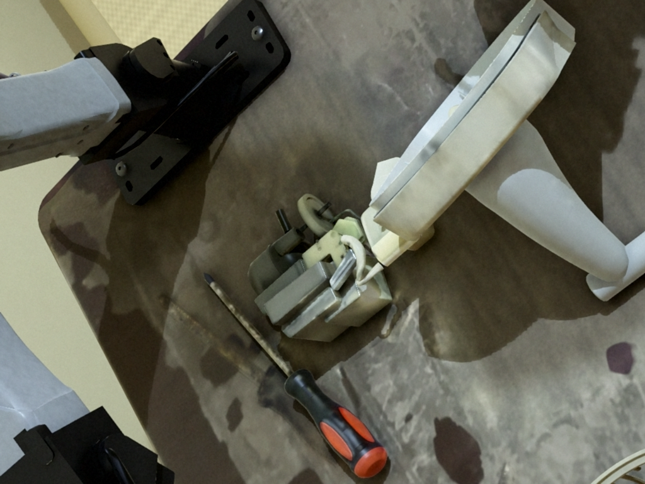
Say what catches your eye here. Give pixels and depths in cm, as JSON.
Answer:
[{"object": "fan motor assembly", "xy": [329, 291], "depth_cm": 112.3}, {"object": "white plastic fan housing", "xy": [483, 118], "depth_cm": 93.9}, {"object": "cream fan guard", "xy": [626, 464], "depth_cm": 96.6}]

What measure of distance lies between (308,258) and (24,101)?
23.9 centimetres

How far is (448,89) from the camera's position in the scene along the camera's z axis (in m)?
1.14

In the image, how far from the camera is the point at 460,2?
45.08 inches

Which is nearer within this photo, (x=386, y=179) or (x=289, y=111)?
(x=386, y=179)

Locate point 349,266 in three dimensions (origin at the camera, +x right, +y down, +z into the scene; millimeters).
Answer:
(20, 17, 1107)

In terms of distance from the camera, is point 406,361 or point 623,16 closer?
point 623,16

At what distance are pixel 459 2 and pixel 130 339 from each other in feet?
1.33

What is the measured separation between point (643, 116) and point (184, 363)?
17.28 inches

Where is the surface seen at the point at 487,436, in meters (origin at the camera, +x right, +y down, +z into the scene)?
(0.118, 0.139, 1.096)

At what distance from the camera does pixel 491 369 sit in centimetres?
109.9

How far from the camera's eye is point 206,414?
124.8cm

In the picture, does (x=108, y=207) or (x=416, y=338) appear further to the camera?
(x=108, y=207)

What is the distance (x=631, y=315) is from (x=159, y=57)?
0.41 m

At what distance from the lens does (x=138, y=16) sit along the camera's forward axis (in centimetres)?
178.8

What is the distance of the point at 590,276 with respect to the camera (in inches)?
40.88

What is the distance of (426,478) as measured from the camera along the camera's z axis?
3.681 feet

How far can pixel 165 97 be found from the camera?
1.18 metres
